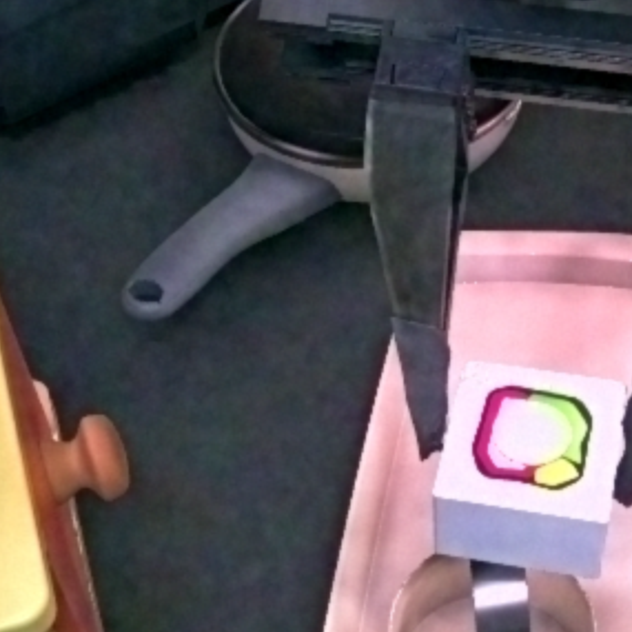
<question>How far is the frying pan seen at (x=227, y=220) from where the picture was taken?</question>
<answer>Roughly 460 millimetres.</answer>
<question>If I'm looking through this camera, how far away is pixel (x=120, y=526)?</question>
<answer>Roughly 429 millimetres.</answer>
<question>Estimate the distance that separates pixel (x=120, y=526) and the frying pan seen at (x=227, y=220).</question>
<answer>Roughly 108 millimetres.</answer>
